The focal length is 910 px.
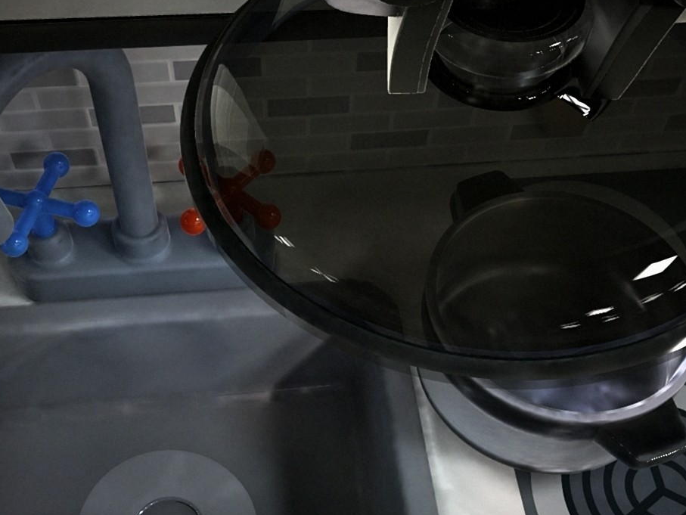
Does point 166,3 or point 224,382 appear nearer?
point 166,3

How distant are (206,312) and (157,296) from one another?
27 millimetres

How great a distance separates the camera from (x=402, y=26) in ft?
0.46

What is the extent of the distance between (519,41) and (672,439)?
0.847 feet

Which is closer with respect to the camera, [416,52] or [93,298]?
[416,52]

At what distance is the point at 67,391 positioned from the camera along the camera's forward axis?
48.6 centimetres

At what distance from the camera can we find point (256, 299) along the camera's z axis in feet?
1.51

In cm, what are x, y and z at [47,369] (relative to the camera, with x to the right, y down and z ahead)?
(-15.2, 5.8, 46.9)

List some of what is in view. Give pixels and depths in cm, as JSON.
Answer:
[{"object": "blue cross-shaped tap handle", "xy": [30, 215], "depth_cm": 41.3}]

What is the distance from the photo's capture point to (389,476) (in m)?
0.42

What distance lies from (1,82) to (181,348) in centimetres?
19.4

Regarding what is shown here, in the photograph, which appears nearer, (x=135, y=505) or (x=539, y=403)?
(x=539, y=403)

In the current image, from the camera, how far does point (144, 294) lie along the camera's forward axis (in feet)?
1.50

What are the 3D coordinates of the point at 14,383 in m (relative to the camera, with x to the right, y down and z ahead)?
(-0.171, 0.065, 0.474)

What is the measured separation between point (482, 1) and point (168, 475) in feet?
1.22

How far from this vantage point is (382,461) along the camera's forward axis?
1.412ft

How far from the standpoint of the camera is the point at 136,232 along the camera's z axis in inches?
17.07

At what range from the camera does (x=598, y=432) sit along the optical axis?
0.37 metres
